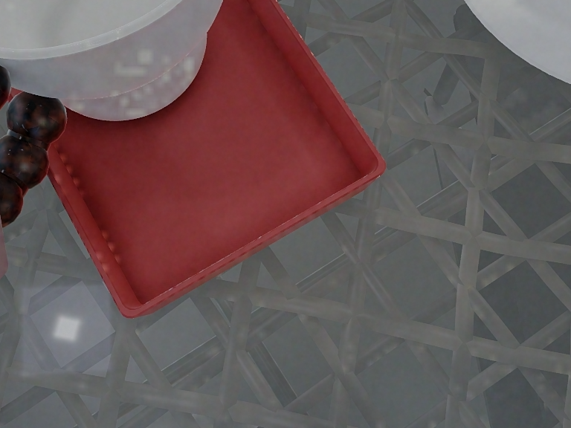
Prompt: Checking: how far is point (117,224) from my camera right now? Roughly is fine.
Response: 26 cm

Prompt: Estimate how far point (140,200) lies from point (539,18) in the physical scene. Roughly is fine.
Response: 17 cm

Prompt: Estimate the camera's range to point (84,190). Roughly is fine.
Response: 27 cm

Prompt: At what distance from the camera does point (369,166) appear? Roughly is fine.
Response: 26 cm

